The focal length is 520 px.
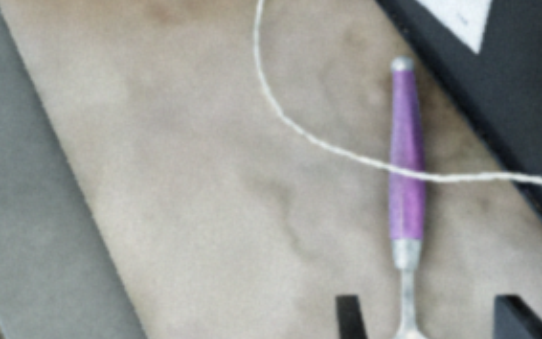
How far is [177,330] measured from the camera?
208mm

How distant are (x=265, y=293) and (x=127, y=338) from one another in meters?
0.056

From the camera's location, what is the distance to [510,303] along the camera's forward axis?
0.483 ft

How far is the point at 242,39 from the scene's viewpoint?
0.252 metres

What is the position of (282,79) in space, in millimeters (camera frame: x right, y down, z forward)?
(6, -42, 244)

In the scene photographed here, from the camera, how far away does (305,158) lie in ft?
0.757

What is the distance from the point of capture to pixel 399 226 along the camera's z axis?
207 mm

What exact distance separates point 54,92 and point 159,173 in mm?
63

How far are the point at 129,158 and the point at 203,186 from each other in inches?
1.39

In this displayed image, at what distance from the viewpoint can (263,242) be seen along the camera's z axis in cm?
21.9

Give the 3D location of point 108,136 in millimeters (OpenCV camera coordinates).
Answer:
(-70, -15, 236)

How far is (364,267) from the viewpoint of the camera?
214 millimetres

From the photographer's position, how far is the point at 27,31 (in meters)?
0.256

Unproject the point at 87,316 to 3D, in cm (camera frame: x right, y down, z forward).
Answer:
(-7.1, 5.8, 21.5)

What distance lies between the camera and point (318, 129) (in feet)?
0.772
